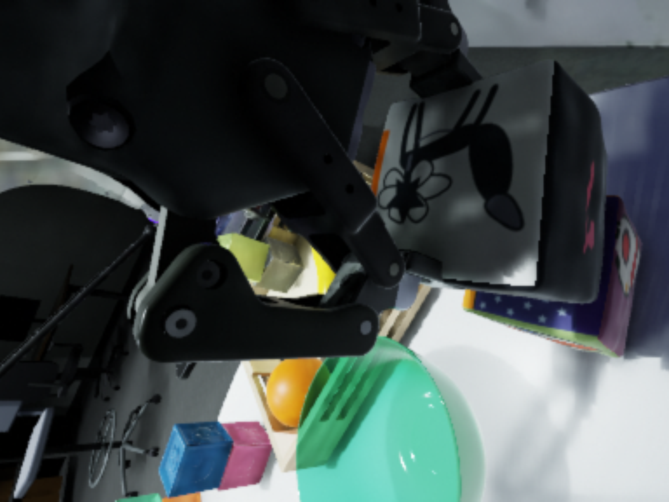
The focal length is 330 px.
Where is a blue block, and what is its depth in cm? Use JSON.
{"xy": [190, 462], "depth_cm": 37.0}
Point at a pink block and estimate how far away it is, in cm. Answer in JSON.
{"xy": [244, 457], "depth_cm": 40.9}
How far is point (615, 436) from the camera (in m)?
0.203
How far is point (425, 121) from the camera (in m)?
0.135
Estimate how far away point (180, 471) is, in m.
0.362
